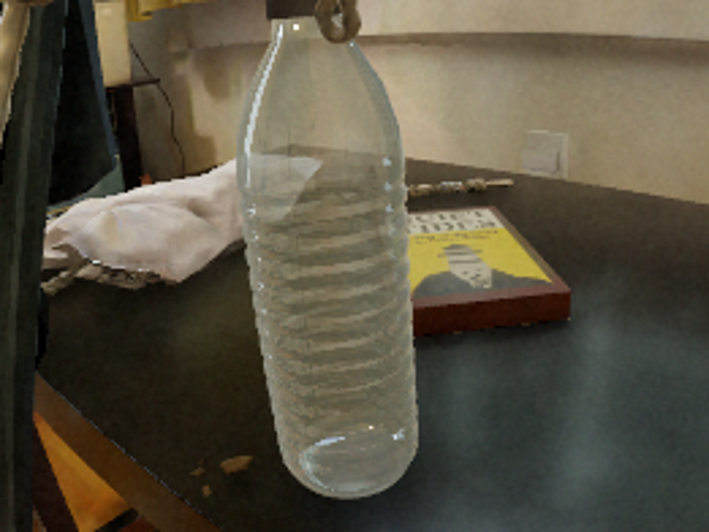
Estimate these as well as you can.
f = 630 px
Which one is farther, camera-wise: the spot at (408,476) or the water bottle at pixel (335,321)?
The spot at (408,476)
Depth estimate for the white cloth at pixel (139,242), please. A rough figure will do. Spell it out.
Eighteen inches
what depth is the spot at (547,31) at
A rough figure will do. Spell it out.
Thirty-eight inches
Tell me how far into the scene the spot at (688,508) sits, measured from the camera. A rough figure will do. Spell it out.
Nine inches
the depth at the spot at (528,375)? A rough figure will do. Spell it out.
Thirteen inches
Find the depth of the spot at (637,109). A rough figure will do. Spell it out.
Thirty-seven inches
